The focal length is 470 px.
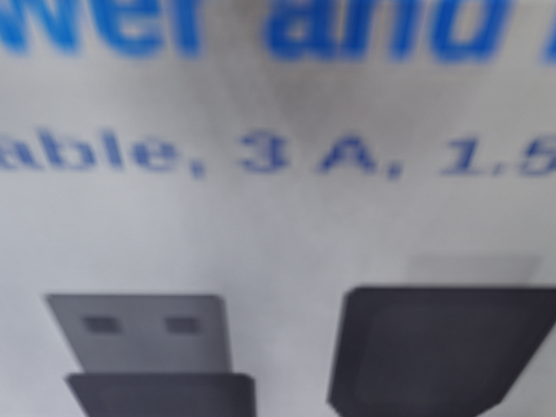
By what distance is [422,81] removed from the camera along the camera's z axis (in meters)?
0.024

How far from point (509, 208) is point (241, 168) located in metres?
0.017

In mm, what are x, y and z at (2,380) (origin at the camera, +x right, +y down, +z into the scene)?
(-26, 16, 45)

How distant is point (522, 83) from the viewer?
0.079ft

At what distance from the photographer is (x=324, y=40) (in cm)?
2.3

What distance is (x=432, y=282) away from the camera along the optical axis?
0.115 feet

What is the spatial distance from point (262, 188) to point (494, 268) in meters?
0.018

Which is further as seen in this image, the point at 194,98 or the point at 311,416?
the point at 311,416

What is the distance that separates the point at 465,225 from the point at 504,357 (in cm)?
1.9

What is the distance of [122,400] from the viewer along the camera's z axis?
1.88 inches

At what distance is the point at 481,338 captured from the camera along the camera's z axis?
0.040m

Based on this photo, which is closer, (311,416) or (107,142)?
(107,142)

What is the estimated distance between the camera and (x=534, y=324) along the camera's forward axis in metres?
0.039

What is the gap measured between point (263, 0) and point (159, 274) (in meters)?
0.021

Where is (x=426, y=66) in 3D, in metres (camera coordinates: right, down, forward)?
(0.008, -0.007, 0.024)

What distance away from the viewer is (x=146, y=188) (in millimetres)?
29

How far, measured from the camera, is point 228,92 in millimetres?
25

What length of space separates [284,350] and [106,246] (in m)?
0.018

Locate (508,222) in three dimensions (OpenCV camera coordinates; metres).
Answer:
(0.015, 0.001, 0.031)
